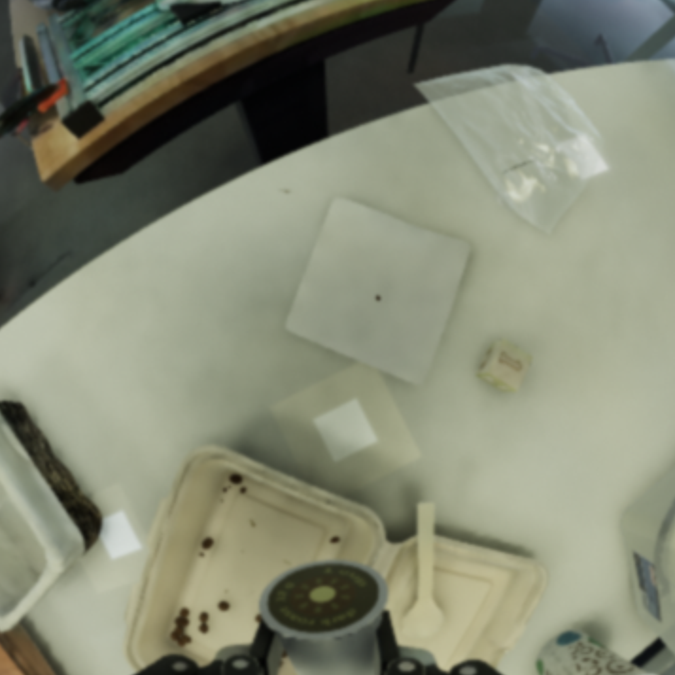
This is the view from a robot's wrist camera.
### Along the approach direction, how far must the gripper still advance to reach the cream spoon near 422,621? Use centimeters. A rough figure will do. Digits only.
15

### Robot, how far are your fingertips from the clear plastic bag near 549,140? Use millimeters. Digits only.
399

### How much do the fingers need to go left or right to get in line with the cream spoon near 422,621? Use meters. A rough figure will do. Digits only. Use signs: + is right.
0.08

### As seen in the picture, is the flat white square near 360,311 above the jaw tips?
yes

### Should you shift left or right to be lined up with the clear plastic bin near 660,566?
right

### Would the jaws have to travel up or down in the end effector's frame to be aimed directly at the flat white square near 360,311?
up

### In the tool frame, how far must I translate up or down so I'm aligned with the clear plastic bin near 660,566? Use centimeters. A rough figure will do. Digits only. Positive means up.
-6

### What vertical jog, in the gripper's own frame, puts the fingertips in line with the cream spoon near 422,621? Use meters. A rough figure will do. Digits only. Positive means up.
-0.10

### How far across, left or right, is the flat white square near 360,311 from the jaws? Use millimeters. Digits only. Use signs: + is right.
22

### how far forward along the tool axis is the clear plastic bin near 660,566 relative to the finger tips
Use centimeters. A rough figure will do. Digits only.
9

